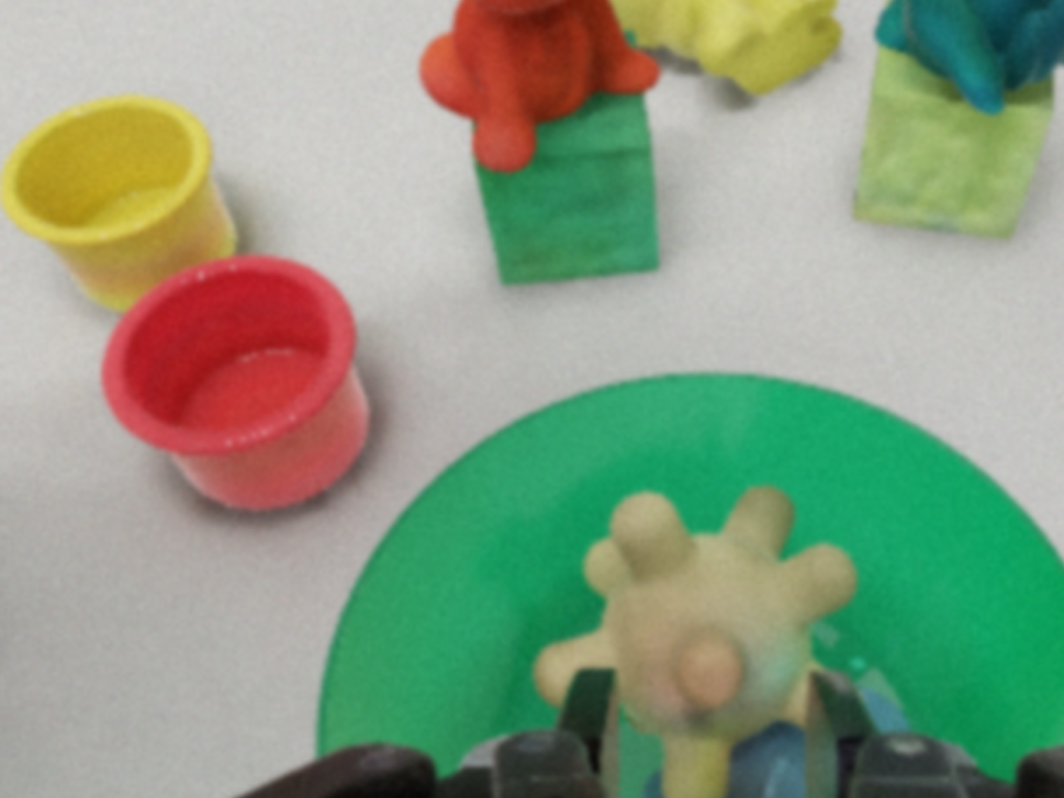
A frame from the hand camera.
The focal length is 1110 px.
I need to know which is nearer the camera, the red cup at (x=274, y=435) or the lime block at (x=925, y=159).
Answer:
Looks like the red cup.
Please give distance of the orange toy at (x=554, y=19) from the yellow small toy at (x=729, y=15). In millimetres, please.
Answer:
Approximately 106 millimeters.
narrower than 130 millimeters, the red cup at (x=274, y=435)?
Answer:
Yes.
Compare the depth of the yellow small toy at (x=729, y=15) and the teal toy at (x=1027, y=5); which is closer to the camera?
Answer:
Should be the teal toy.
